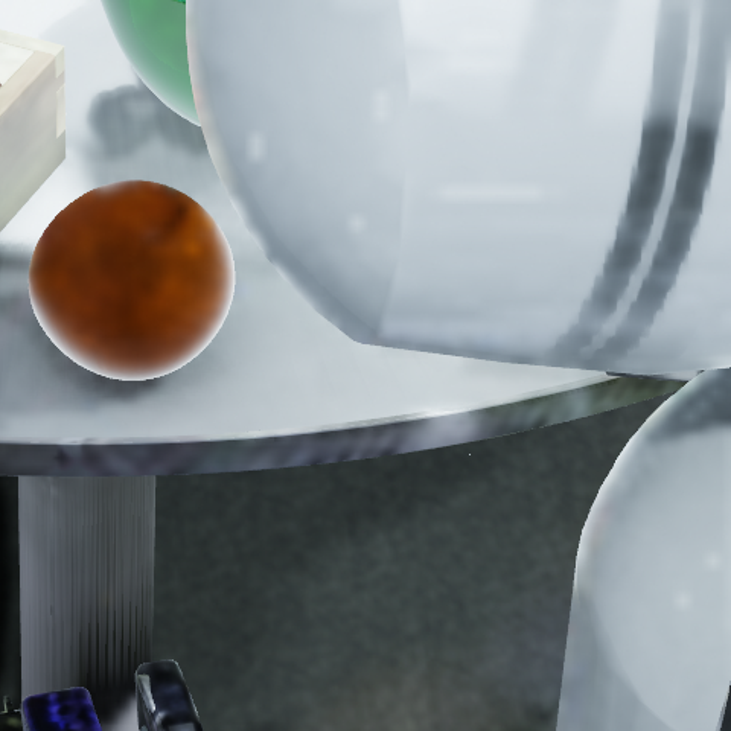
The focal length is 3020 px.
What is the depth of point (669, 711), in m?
0.516
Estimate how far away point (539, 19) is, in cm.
40.4
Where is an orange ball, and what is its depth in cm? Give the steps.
Location: (113, 284)
Edges: (61, 351), (203, 208)
Size in pixels = √((203 - 61)² + (351 - 208)²) = 202 px
Actual size ≈ 7.1 cm
Distance from the camera = focal length × actual size / size in pixels = 3020 × 7.1 / 202 = 106.1 cm
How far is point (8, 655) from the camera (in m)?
2.029
